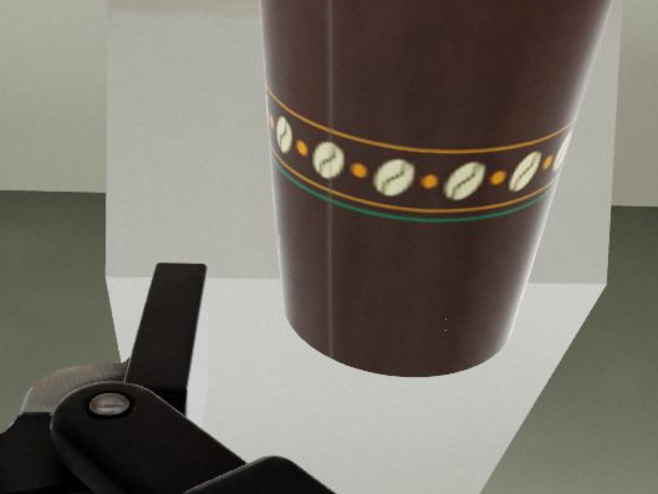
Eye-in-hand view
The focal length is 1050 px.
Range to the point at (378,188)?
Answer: 219 mm
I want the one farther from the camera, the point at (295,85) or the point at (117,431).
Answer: The point at (295,85)
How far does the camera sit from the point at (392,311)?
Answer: 237 mm
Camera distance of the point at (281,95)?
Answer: 226 mm
